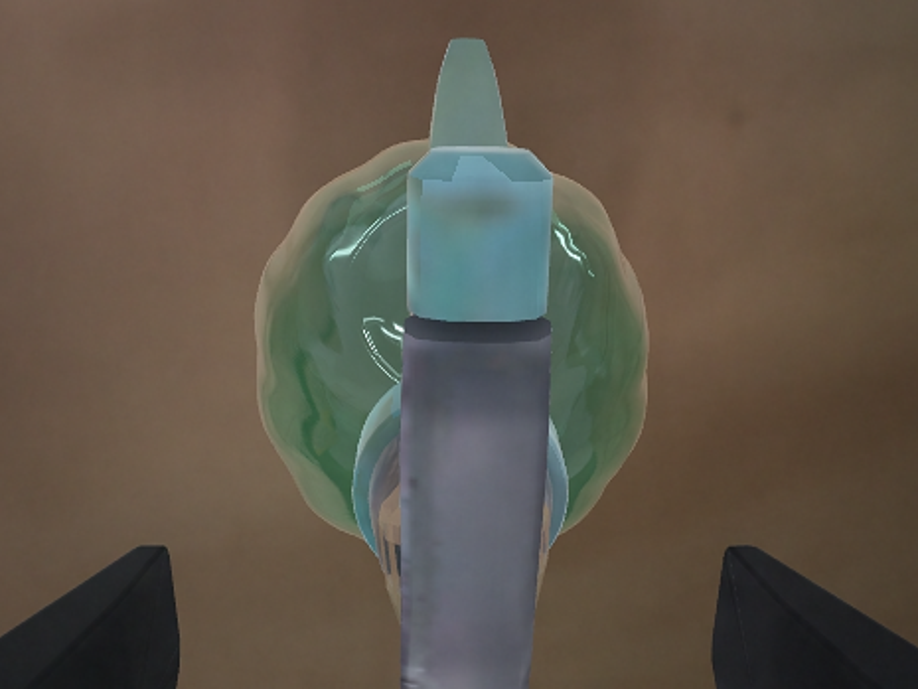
the point at (457, 58) distance along gripper axis - 66mm.
the point at (478, 668) distance along gripper axis - 5mm.
the point at (563, 478) distance along gripper axis - 45mm.
fingertip centering move for the point at (457, 58) - Right 2mm and up 38mm.
